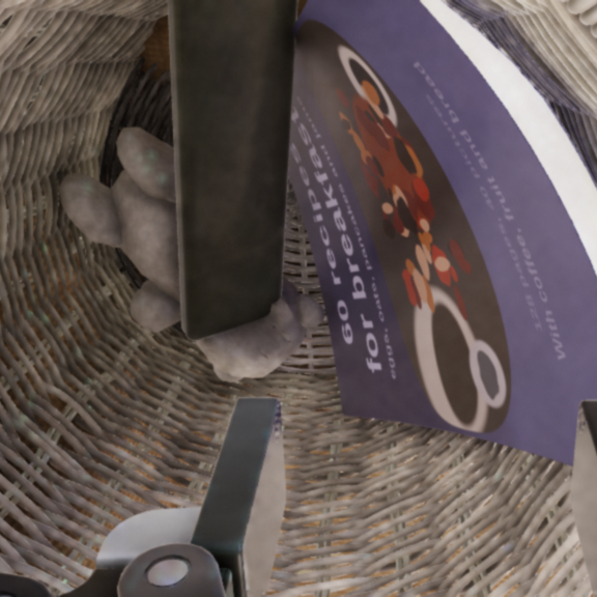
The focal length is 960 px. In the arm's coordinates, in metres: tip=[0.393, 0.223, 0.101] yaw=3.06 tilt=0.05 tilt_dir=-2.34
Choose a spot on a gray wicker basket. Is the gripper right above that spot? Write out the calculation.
Gray wicker basket: pixel (32, 119)
Going straight down, the gripper lands at: (408, 169)
Offset right in the picture ≈ -0.143 m
Offset up in the picture ≈ 0.004 m
Picture right, in the arm's axes = (cos(yaw), sin(yaw)) = (cos(3.06), sin(3.06)) = (-0.997, 0.082)
Picture up, in the arm's axes = (-sin(yaw), cos(yaw)) = (-0.082, -0.997)
Move = offset right * picture right + offset up * picture up = -0.143 * (-0.997, 0.082) + 0.004 * (-0.082, -0.997) = (0.142, -0.016) m
Goal = tip + move = (0.393, 0.223) + (0.142, -0.016) = (0.535, 0.207) m
Distance to move = sqrt(0.142^2 + (-0.016)^2) = 0.143 m
Lined up (within 0.02 m)? 0.143 >= 0.02, so no
